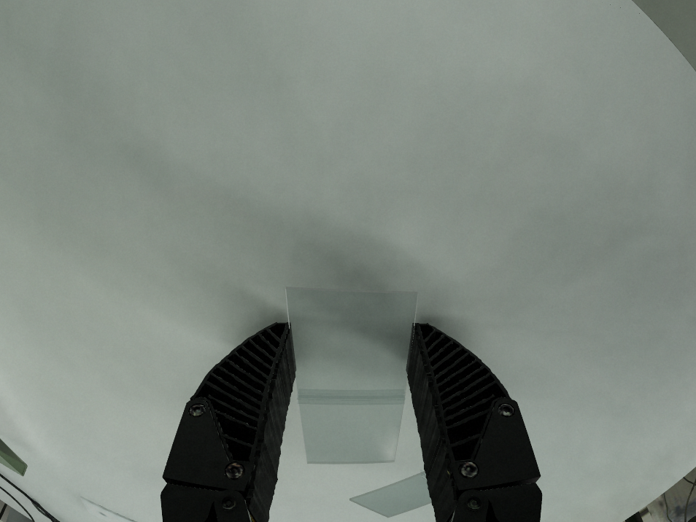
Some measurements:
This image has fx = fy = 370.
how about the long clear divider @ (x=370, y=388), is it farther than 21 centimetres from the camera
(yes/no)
no
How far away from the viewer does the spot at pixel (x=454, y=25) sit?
9.0 centimetres.
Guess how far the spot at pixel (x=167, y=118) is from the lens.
10.4 centimetres.
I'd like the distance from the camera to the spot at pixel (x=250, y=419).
I'd say 9.8 centimetres.
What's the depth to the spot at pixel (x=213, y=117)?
It's 10.5 centimetres away.
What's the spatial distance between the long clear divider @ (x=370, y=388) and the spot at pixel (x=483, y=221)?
Around 8.2 centimetres, point to point.
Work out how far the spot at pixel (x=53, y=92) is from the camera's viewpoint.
It's about 9.6 centimetres away.
